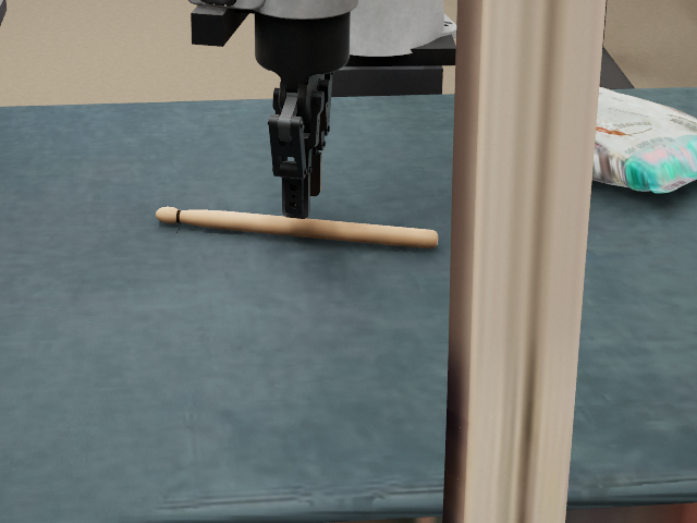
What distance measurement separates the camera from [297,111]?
1278 millimetres

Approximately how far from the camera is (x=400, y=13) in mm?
1731

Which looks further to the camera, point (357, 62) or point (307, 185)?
point (357, 62)

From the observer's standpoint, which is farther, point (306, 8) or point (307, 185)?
point (307, 185)

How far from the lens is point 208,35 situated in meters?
1.259

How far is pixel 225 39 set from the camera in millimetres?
1267

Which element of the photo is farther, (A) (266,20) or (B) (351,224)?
(B) (351,224)

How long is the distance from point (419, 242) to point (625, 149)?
0.227 m

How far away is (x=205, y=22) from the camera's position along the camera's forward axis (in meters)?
1.254

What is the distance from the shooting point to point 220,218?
137.1cm

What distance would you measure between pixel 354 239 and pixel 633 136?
284mm

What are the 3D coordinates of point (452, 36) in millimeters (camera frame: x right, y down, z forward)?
(113, -245, 1783)

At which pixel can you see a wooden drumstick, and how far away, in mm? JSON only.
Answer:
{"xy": [242, 219], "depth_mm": 1368}

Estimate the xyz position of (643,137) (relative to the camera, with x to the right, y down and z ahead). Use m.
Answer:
(0.262, -0.110, 1.456)

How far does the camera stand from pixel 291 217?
133.5cm

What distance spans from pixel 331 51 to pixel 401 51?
0.482m

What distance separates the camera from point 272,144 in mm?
1271
